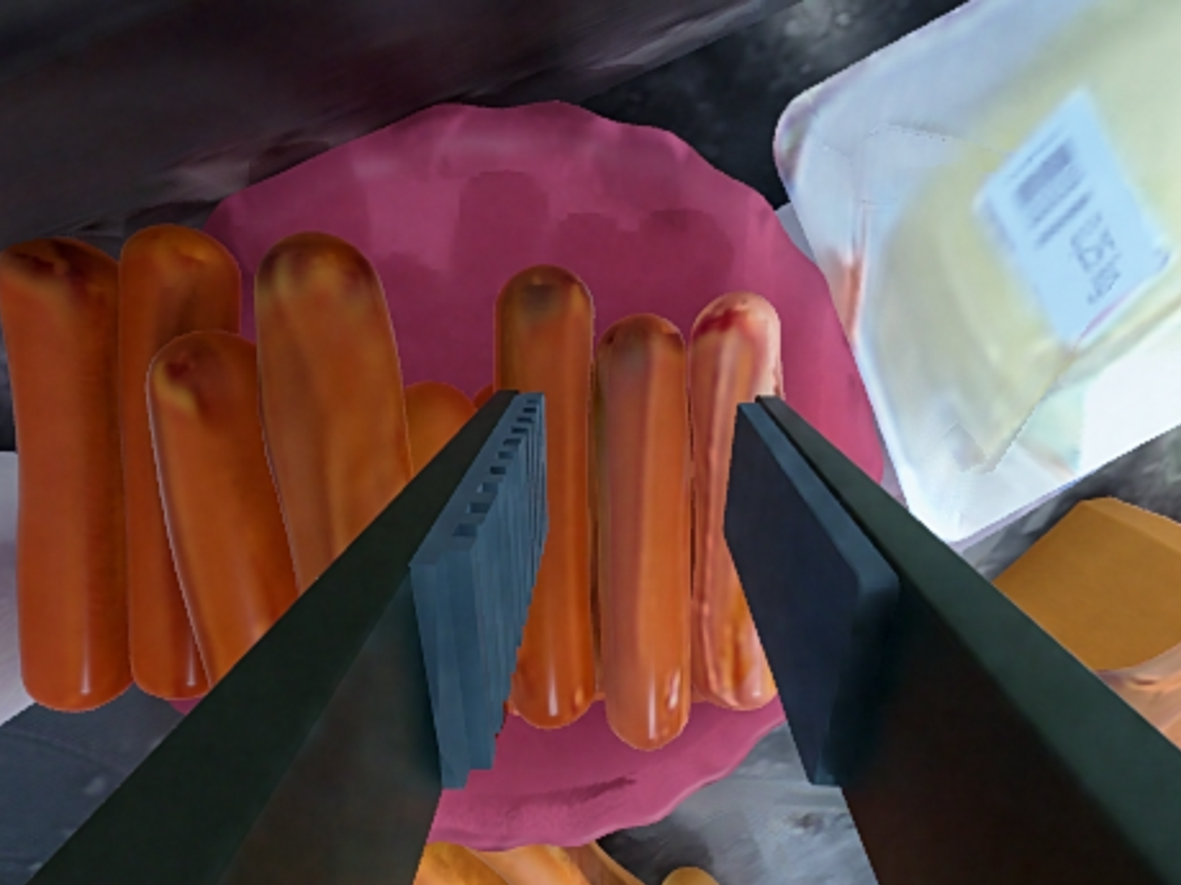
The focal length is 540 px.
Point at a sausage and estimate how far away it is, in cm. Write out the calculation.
Pixel: (643, 583)
Edge pixels: (638, 313), (652, 748)
Apparent span = √((652 − 638)² + (748 − 313)²) = 435 px
Physical span ≈ 11.4 cm
Depth = focal length × physical span / apparent span = 540 × 11.4 / 435 = 14.2 cm
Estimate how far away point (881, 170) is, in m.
0.147
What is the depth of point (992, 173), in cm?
15.0
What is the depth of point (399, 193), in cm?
13.9
